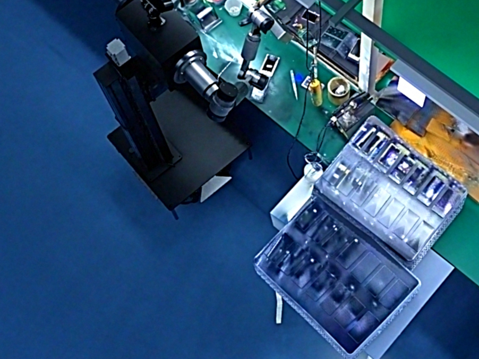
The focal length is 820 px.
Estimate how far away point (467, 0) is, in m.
3.121
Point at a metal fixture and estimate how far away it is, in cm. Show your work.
Location: (204, 18)
Opposite edges: (195, 23), (214, 8)
Size in pixels = √((214 - 195)² + (23 - 8)²) = 24 px
Physical size ≈ 11.0 cm
Depth = focal length × physical size / size in pixels = 820 × 11.0 / 24 = 375.8 cm
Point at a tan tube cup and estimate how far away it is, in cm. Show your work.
Location: (344, 82)
Opposite edges: (339, 76), (339, 105)
Size in pixels = 105 - 76 = 29 px
Physical size ≈ 12.2 cm
Depth = focal length × physical size / size in pixels = 820 × 12.2 / 29 = 345.0 cm
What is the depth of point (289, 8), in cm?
361.5
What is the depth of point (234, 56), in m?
3.588
